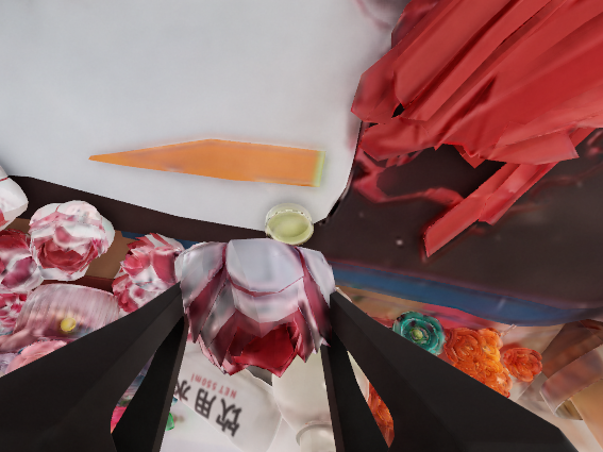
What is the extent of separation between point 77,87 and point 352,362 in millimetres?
242

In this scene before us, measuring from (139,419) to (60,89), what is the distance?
178mm

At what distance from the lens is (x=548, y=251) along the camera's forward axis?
245 mm

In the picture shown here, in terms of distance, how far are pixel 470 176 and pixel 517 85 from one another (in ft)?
0.252

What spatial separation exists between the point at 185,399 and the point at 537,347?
14.65 inches

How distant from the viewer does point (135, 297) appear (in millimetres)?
233

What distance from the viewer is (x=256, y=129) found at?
0.585 ft

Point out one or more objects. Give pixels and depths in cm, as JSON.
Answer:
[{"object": "orange paper strip", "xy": [214, 153], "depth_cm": 18.0}, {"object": "small yellow cap", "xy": [281, 224], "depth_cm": 21.5}, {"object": "paper flower", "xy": [249, 315], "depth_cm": 8.5}, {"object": "red paper strips", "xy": [501, 103], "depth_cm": 14.5}]

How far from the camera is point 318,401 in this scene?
0.192m

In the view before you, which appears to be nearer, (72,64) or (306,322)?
(306,322)

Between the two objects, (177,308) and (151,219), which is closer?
(177,308)

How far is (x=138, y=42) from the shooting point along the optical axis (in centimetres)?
14.8

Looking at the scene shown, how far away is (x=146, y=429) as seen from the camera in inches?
3.08

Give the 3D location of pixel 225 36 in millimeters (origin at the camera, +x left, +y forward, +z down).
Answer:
(42, 153, -101)

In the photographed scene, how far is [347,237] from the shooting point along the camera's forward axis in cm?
23.0

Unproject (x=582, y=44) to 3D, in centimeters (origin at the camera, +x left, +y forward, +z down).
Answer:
(-11.2, 13.6, -7.4)

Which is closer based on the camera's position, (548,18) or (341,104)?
(548,18)

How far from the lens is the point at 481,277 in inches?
9.99
